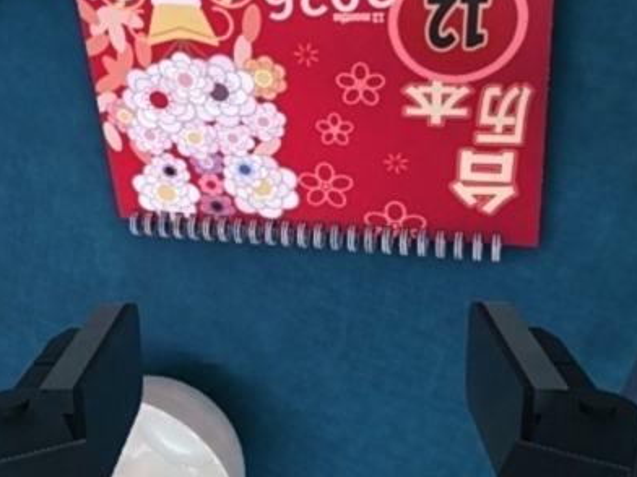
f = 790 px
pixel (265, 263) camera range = 16.6 in
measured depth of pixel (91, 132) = 16.5 in
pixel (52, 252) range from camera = 18.1 in
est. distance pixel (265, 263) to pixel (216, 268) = 1.2 in
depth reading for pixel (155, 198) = 16.3 in
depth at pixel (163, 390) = 16.7 in
